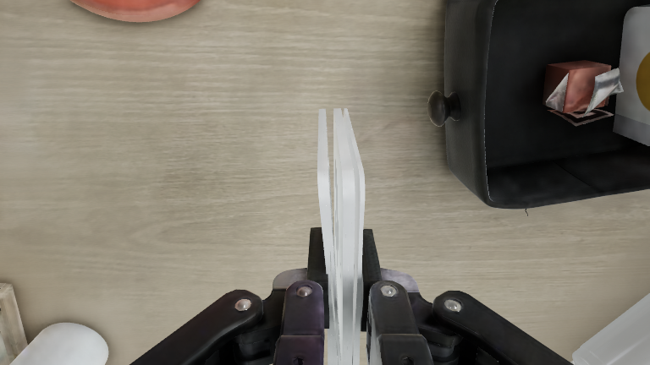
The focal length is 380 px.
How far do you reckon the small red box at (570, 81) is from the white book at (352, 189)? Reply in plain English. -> Roughly 21.6 centimeters.
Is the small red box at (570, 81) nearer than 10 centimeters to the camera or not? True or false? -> false
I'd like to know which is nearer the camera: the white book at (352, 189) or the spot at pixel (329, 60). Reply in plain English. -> The white book at (352, 189), by the look of it.
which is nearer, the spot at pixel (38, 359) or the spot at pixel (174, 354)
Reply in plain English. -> The spot at pixel (174, 354), it seems.
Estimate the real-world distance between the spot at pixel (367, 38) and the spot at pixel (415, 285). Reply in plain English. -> Best guess: 19.9 centimeters.
